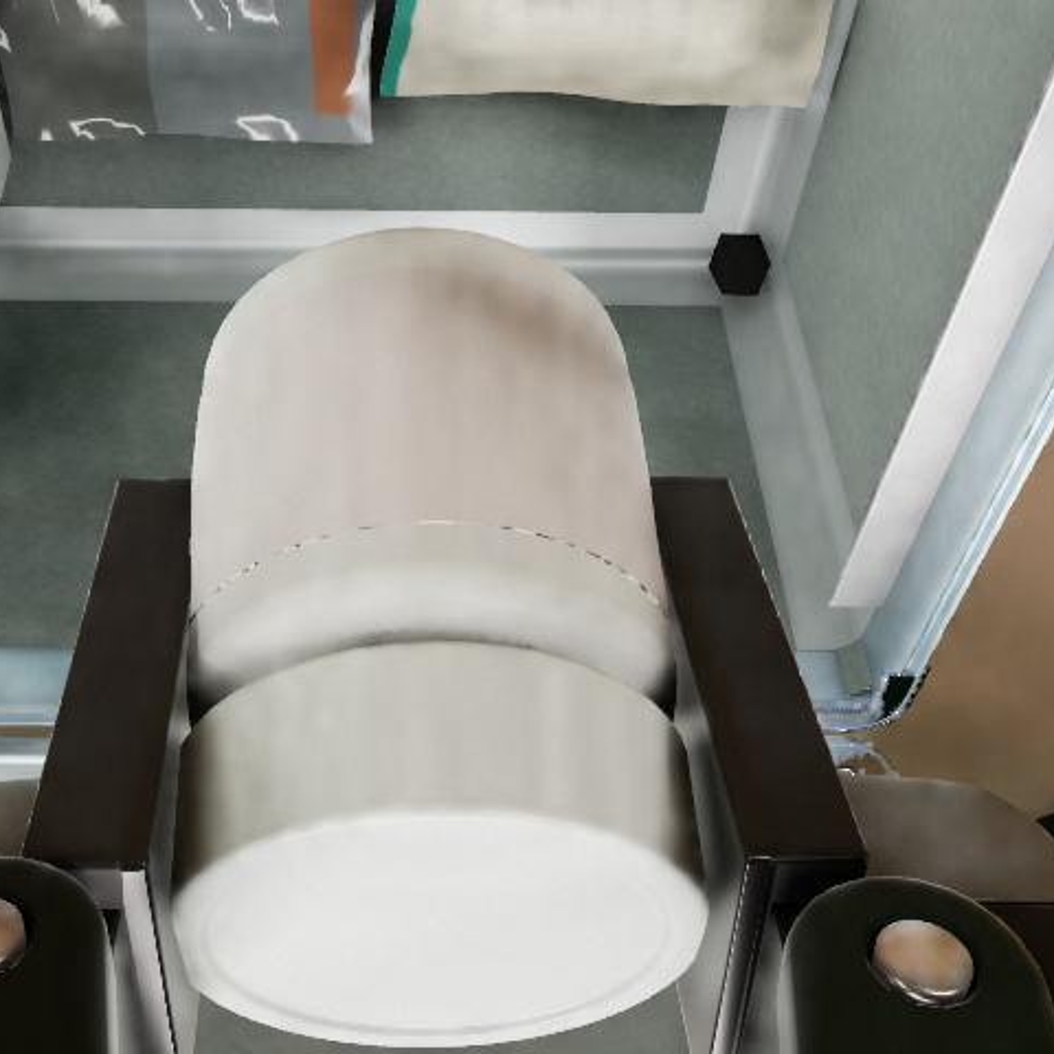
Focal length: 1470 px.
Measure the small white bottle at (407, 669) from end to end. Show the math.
Real span ~ 5.5 cm
Edge pixels: (349, 237), (458, 1044)
Span in the image = sqrt((458 - 349)**2 + (1044 - 237)**2) = 814 px
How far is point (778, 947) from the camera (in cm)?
7.6
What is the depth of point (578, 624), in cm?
8.6
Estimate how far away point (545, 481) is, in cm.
9.1
